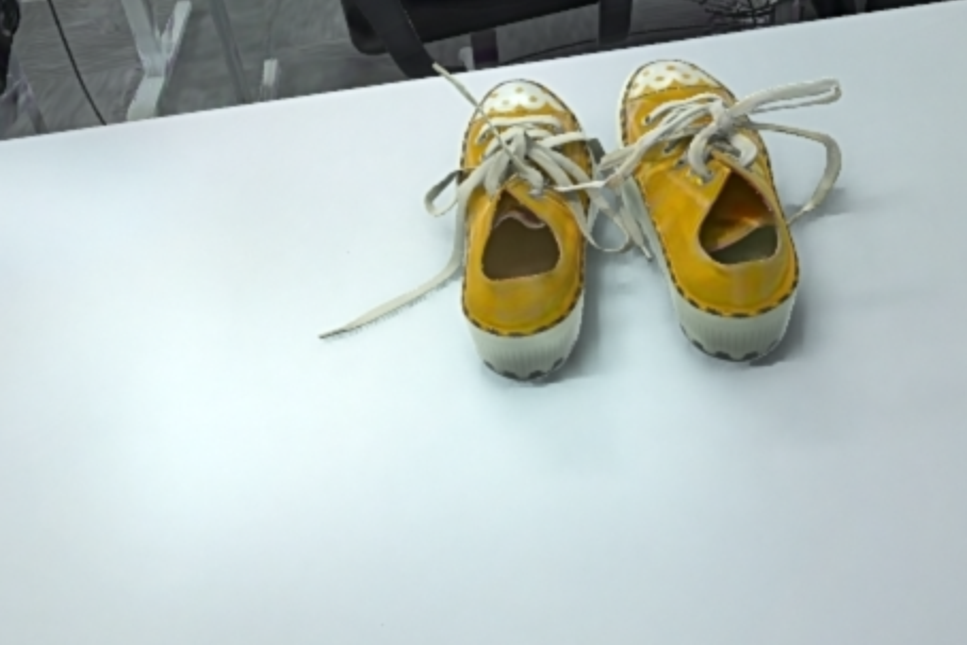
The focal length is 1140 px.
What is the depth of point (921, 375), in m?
0.561
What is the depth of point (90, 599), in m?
0.558
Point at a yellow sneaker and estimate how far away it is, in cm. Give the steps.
Position in the image: (546, 237)
Edges: (464, 270), (585, 274)
Span in the image = √((585 − 464)² + (274 − 270)²) = 121 px
Physical span ≈ 6.4 cm
Depth = focal length × physical span ÷ span in the image = 1140 × 6.4 ÷ 121 = 60.3 cm
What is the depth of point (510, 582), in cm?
51.9
